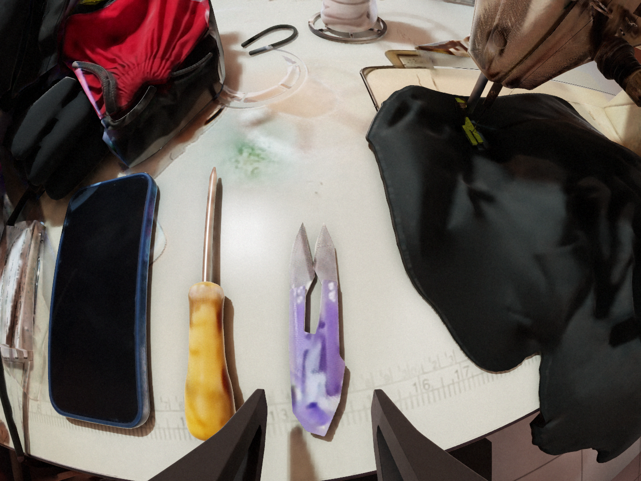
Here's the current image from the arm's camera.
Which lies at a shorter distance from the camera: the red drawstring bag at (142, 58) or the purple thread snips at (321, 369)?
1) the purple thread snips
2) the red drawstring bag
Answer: 1)
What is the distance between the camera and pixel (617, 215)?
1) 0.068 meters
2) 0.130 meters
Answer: 2)
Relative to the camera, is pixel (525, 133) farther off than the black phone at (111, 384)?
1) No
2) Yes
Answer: 2)
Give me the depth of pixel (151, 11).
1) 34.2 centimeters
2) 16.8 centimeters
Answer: 2)
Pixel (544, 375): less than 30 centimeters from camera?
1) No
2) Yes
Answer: 2)
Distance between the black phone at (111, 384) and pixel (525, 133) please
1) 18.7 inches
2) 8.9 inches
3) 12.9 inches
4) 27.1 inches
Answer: 3)
